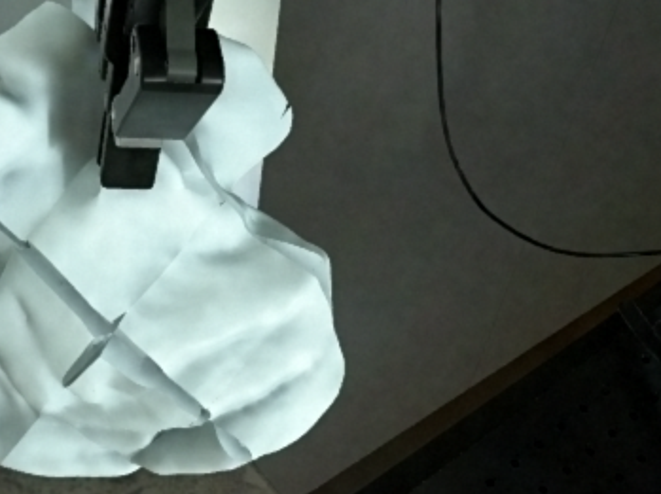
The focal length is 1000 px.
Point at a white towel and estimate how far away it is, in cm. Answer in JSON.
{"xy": [192, 368], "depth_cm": 43.0}
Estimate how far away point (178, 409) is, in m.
0.431
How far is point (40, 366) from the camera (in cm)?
43.7
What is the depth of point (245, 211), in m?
0.453
